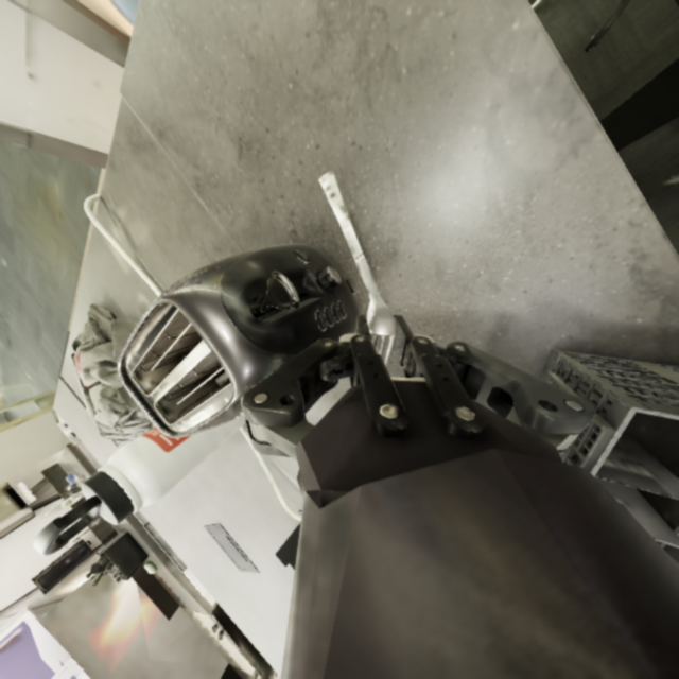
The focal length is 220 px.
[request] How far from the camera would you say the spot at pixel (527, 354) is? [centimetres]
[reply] The spot at pixel (527, 354) sits about 25.0 centimetres away.
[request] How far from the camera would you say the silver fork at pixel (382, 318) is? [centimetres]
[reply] The silver fork at pixel (382, 318) sits about 15.9 centimetres away.
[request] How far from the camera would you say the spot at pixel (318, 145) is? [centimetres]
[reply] The spot at pixel (318, 145) sits about 25.8 centimetres away.
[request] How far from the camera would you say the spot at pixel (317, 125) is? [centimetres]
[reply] The spot at pixel (317, 125) sits about 25.2 centimetres away.
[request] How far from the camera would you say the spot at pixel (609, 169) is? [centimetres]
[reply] The spot at pixel (609, 169) sits about 18.4 centimetres away.
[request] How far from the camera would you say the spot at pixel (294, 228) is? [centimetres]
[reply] The spot at pixel (294, 228) sits about 30.3 centimetres away.
